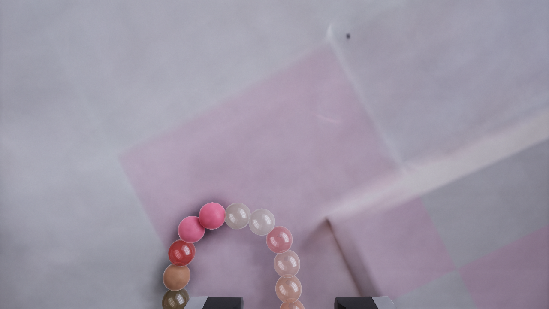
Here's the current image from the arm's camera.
In this image, is the multicoloured bead bracelet @ (178, 248) over 3.2 inches away from the camera? Answer: Yep.
In this image, is the surface at (415, 223) over 8.8 inches away from the camera? Answer: Nope.
In this image, is the surface at (133, 268) over 9 inches away from the camera? Answer: Nope.
